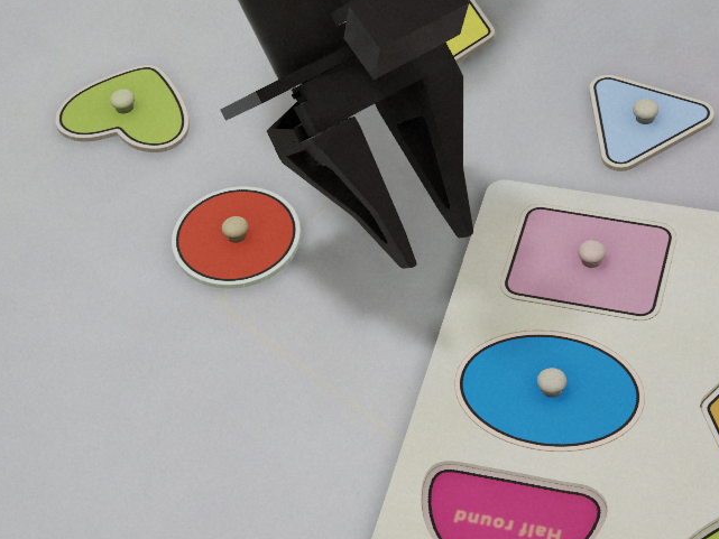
In the depth comparison of point (256, 7) and point (715, 29), the closer one is point (256, 7).
Of point (712, 109) and point (293, 128), the one nearer the lens is point (293, 128).
In this image, the depth of point (584, 211) is roughly 82.5 cm.
